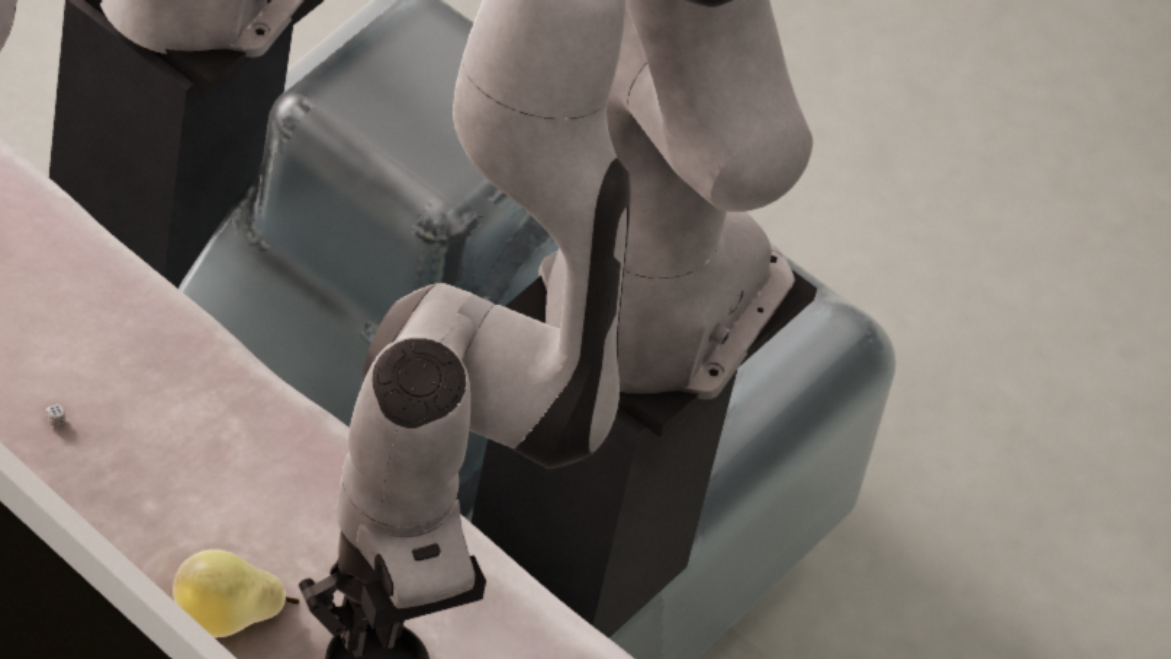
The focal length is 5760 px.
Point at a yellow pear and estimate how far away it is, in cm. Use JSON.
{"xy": [227, 595], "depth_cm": 447.8}
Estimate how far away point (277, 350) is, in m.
4.94
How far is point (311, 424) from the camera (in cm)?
465.5
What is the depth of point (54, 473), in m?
4.60
